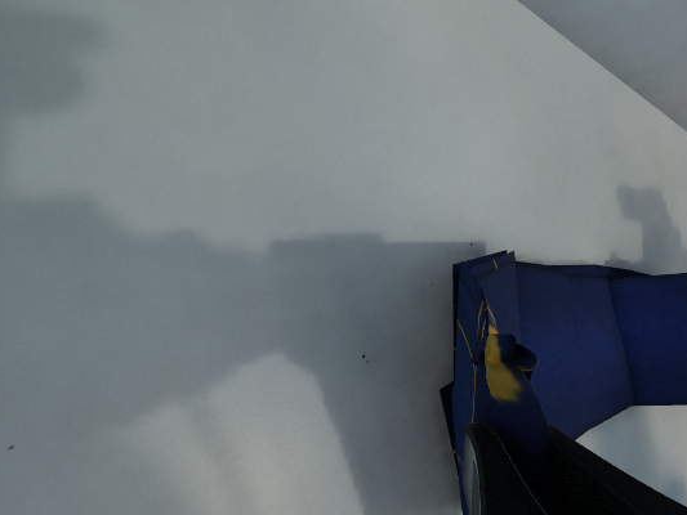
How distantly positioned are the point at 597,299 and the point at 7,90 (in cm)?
41.8

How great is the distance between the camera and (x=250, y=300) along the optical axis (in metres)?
0.173

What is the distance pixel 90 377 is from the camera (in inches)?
5.36

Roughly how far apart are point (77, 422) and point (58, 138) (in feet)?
0.352

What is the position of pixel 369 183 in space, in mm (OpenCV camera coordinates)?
(16, -45, 225)

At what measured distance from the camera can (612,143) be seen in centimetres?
44.5

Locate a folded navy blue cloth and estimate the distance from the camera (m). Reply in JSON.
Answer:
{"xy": [610, 348], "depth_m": 0.330}

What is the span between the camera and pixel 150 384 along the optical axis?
146mm

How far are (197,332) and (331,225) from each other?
0.088 meters

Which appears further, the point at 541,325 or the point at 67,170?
the point at 541,325

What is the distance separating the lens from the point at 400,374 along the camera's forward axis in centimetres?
21.2

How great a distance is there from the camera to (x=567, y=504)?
9.0cm

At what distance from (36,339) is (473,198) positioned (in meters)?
0.264

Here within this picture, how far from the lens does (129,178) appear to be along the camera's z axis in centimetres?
15.5

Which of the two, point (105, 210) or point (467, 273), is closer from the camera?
point (105, 210)

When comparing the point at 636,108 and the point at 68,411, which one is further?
the point at 636,108

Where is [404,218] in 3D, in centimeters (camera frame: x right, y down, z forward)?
(3.9, -2.5, 23.6)

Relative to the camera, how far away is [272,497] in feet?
0.533
